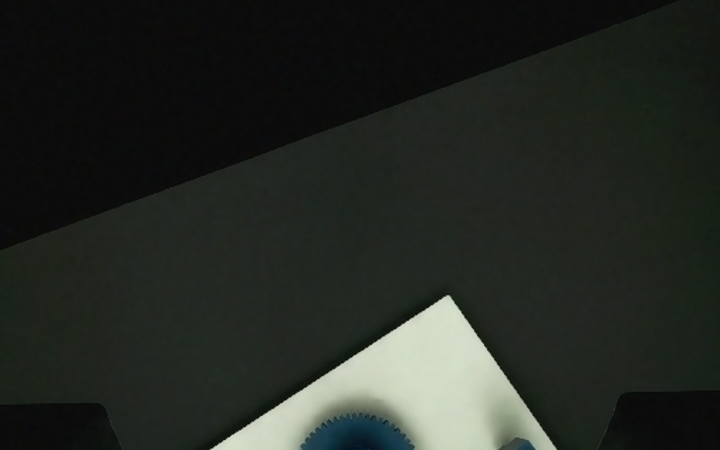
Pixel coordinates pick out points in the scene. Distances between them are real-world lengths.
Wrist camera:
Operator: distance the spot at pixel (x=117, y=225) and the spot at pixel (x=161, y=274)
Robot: 1.6 in
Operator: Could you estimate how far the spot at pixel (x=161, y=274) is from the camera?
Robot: 10.3 in
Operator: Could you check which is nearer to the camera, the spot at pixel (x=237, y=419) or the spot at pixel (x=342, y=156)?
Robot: the spot at pixel (x=237, y=419)
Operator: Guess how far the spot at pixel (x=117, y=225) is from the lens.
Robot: 10.6 in
